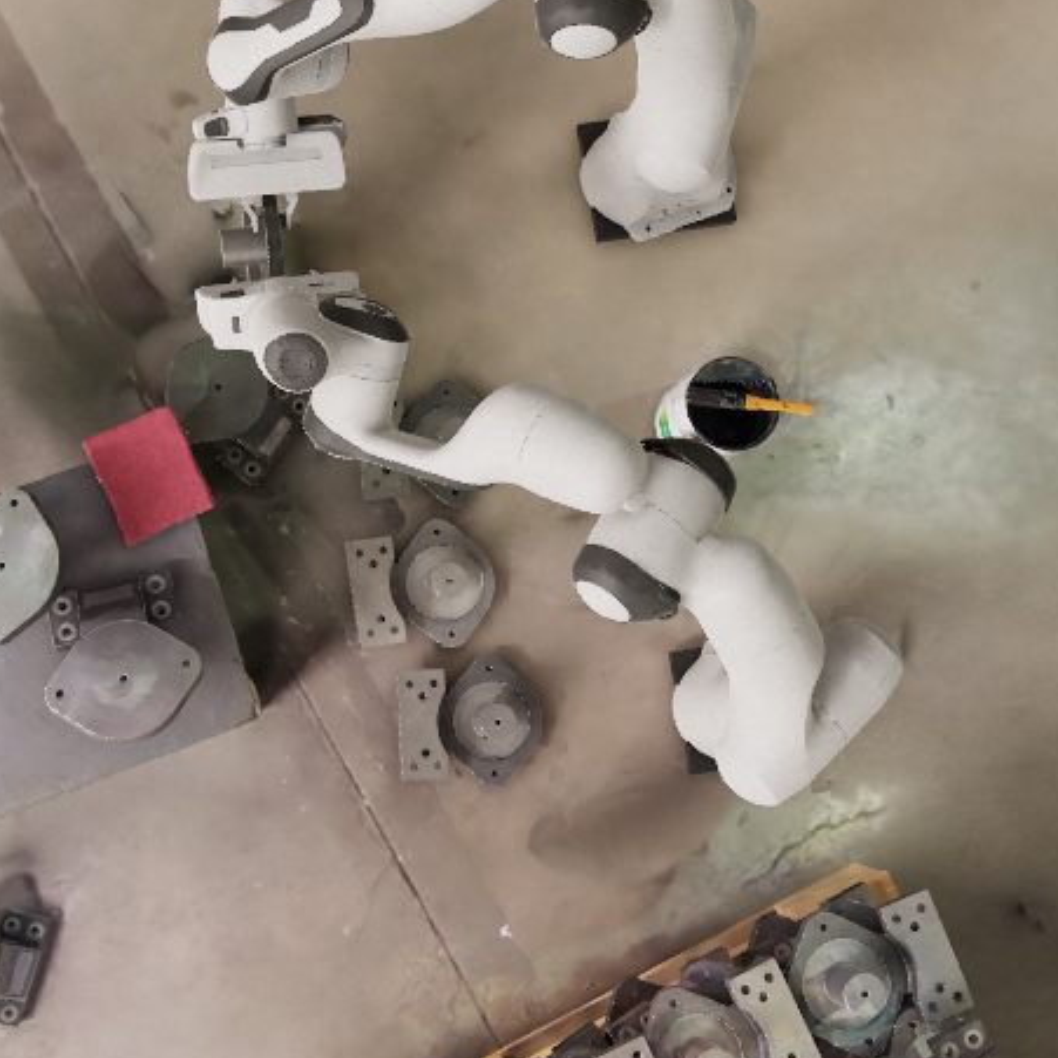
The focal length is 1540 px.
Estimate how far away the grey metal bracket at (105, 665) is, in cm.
169.3
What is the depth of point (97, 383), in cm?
213.9
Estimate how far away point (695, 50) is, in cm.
168.7
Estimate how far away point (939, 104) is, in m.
2.270
